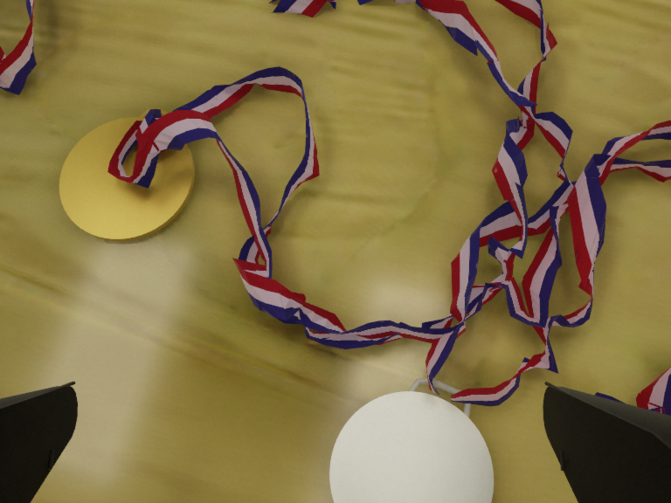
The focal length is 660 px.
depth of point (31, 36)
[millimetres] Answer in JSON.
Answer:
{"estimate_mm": 198}
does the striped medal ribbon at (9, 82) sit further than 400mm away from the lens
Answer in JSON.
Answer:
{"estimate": false}
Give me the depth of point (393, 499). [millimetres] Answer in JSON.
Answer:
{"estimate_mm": 155}
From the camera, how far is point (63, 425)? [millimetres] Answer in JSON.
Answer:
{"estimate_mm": 93}
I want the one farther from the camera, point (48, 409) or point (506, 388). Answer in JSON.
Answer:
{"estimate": "point (506, 388)"}
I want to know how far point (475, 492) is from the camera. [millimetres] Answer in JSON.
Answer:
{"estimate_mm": 155}
